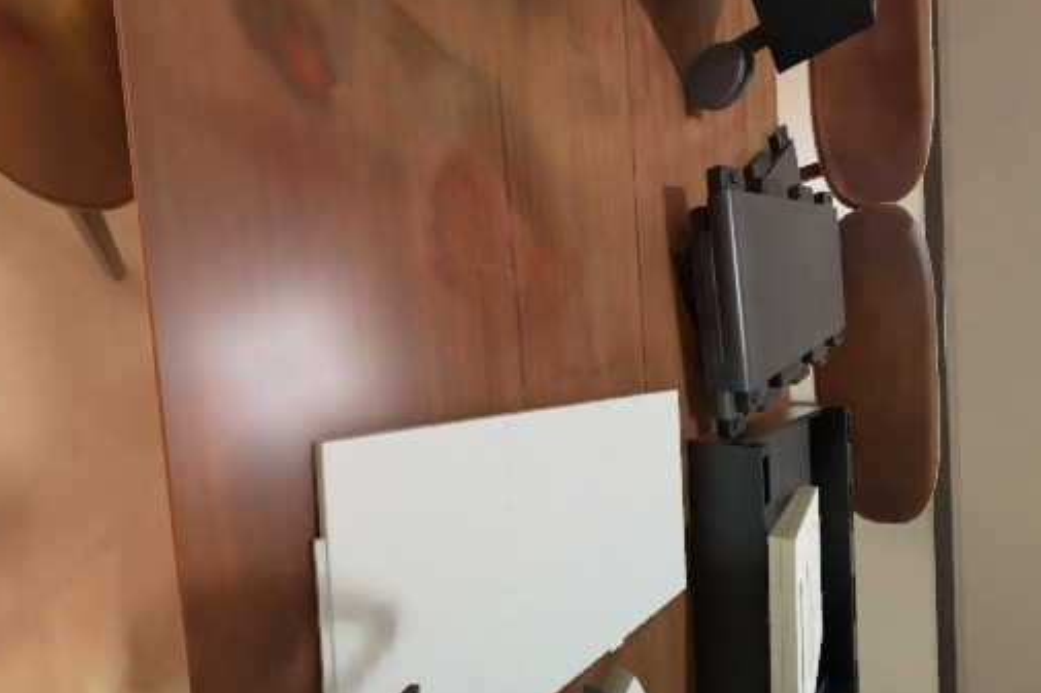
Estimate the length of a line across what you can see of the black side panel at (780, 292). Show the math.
Real span: about 19.7 cm
Opposite edges: (768, 175), (790, 381)
Span in pixels = sqrt((790 - 768)^2 + (381 - 175)^2) = 207 px
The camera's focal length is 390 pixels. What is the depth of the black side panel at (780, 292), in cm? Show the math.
Depth = focal length * real span / span in pixels = 390 * 19.7 / 207 = 37.1 cm
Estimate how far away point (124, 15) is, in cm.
12.4
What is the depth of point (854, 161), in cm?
59.4
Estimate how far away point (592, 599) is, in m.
0.25
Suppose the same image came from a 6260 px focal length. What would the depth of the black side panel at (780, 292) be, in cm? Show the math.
Depth = focal length * real span / span in pixels = 6260 * 19.7 / 207 = 595.8 cm
